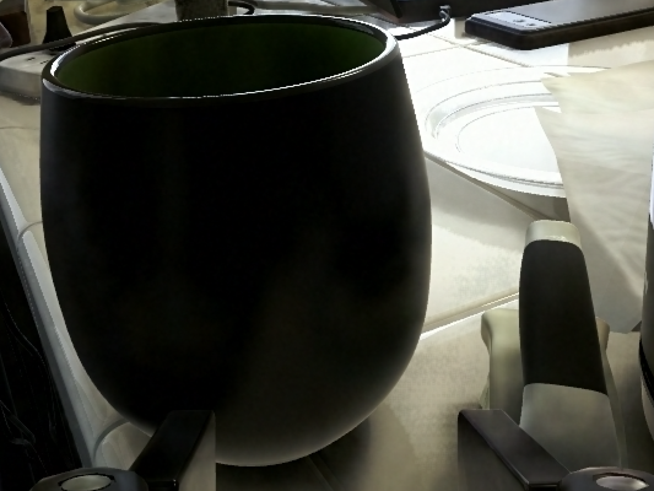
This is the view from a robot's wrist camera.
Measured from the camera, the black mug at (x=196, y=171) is 15.5 cm away.
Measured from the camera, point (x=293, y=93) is 15.5 cm away.
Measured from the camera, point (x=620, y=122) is 37.9 cm away.
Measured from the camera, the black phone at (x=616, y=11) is 62.3 cm away.
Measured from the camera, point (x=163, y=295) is 16.4 cm away.
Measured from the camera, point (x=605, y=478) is 7.8 cm away.
